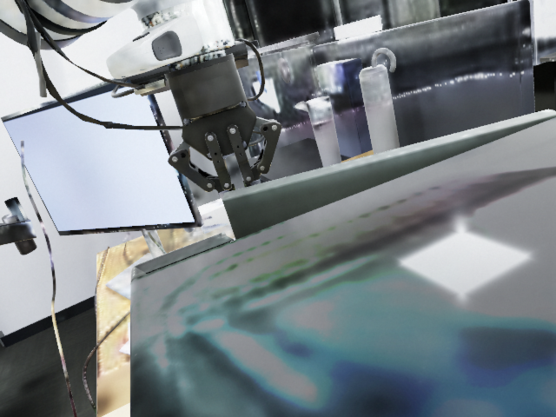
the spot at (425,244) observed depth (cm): 26.5
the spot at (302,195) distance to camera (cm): 45.0
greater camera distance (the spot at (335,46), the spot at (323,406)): spot at (335,46)
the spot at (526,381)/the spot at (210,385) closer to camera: spot at (526,381)
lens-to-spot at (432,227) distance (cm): 28.3
